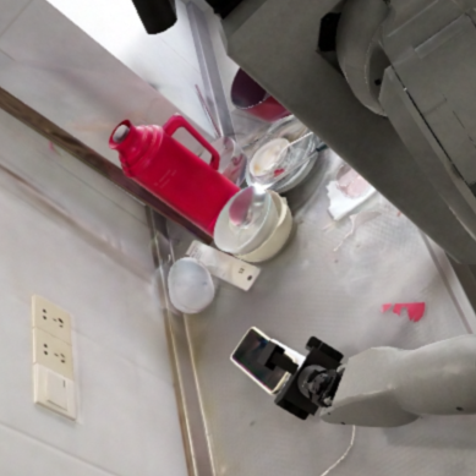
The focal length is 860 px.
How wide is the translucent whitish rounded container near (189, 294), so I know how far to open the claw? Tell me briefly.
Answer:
Something like 0.1m.
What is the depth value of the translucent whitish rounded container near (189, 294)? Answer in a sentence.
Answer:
The translucent whitish rounded container near (189, 294) sits about 1.8m away.
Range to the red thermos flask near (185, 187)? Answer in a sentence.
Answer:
That's 1.8m.
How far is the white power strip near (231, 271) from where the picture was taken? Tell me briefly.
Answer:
1.9m, roughly.
